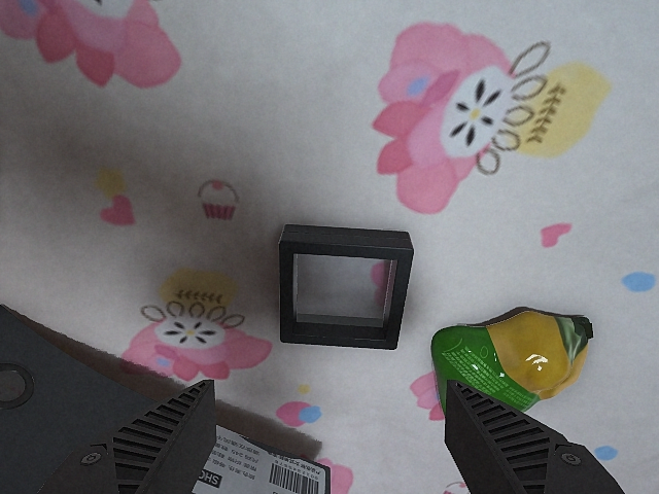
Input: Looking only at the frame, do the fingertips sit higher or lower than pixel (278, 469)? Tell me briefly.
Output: The fingertips are higher in the frame.
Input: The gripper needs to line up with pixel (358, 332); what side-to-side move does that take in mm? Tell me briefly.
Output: Looks like 17 mm right.
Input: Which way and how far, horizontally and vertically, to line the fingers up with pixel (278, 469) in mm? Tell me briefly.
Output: That's 33 mm left and 88 mm down.
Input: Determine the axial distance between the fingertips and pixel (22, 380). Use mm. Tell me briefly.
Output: 25 mm along the approach axis.
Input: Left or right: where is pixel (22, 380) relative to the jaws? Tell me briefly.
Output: Should be left.
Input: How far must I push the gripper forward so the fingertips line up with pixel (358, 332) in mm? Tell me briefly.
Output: 57 mm more.
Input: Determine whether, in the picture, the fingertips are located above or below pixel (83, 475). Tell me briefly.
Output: In the picture, the fingertips are above pixel (83, 475).
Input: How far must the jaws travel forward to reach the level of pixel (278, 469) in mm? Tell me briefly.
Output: It's 64 mm.
